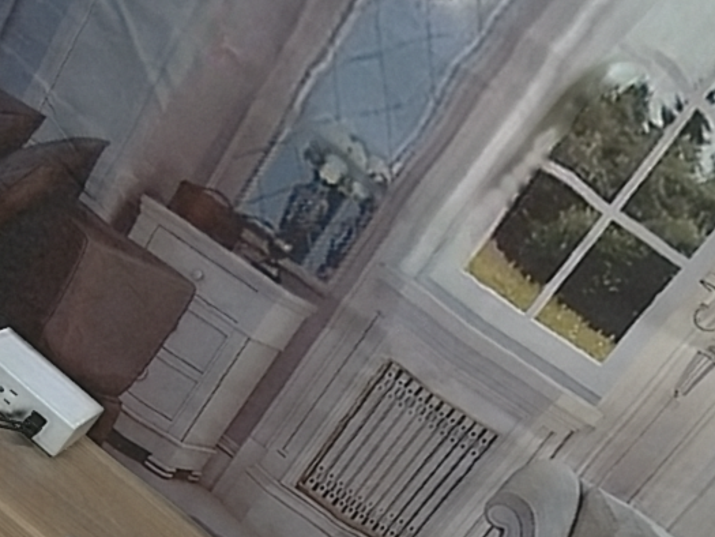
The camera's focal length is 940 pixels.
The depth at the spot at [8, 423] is 985 mm.
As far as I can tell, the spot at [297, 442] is 1009 mm from the camera.
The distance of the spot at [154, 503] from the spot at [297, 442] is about 179 mm.
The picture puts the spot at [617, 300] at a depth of 906 mm.
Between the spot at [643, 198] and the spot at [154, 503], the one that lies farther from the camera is the spot at [154, 503].
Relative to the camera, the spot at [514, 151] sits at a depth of 892 mm.
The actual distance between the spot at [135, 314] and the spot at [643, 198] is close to 533 mm.
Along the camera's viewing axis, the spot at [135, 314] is 1009 mm out.
